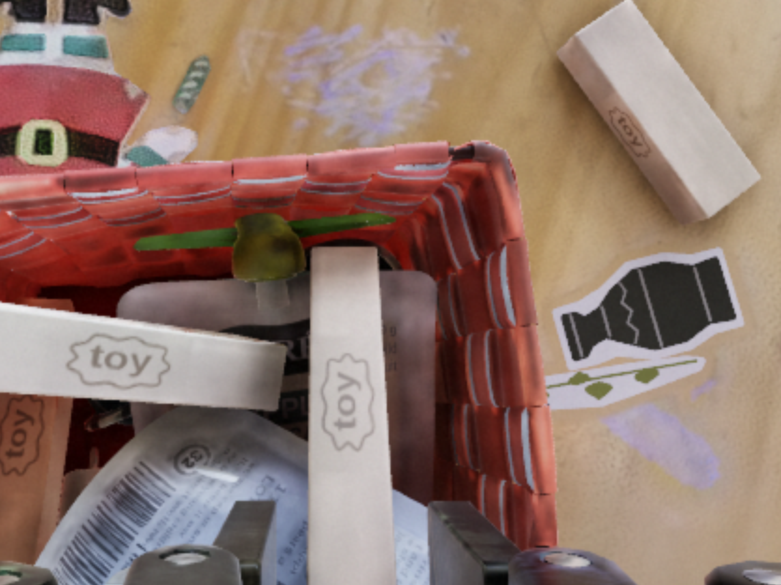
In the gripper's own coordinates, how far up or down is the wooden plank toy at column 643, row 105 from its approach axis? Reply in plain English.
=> The gripper's vertical error to the wooden plank toy at column 643, row 105, expressed in its own frame, is 11.6 centimeters up.
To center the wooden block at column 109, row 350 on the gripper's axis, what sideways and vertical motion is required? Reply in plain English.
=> The alignment correction needed for the wooden block at column 109, row 350 in the tool frame is 4.5 centimeters left and 3.6 centimeters up.
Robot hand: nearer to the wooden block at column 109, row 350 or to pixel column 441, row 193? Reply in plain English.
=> The jaws are nearer to one of the wooden block at column 109, row 350 and pixel column 441, row 193, namely the wooden block at column 109, row 350.
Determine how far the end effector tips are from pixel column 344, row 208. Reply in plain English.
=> Measured from the fingertips, pixel column 344, row 208 is 9.8 centimeters away.
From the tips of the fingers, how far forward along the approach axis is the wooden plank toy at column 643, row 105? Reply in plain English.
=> Along the gripper's pointing direction, the wooden plank toy at column 643, row 105 lies ahead of the fingertips by 10.0 centimeters.
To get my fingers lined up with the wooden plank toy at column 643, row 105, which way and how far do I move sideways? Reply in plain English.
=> The left/right displacement of the wooden plank toy at column 643, row 105 relative to the tool tip is 10.3 centimeters right.
